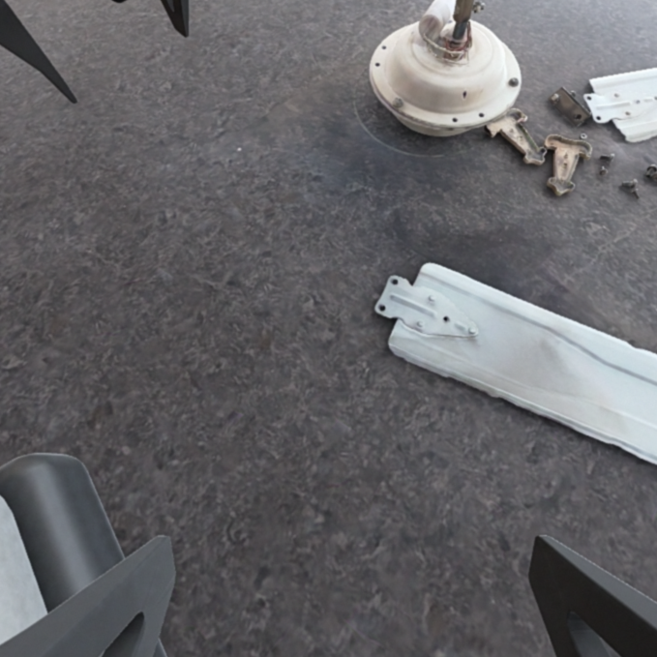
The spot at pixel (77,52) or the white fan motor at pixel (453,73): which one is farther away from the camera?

the spot at pixel (77,52)

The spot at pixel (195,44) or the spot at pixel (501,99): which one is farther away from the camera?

the spot at pixel (195,44)

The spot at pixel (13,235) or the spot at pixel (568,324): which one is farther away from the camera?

the spot at pixel (13,235)

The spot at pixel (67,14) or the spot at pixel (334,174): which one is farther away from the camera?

the spot at pixel (67,14)

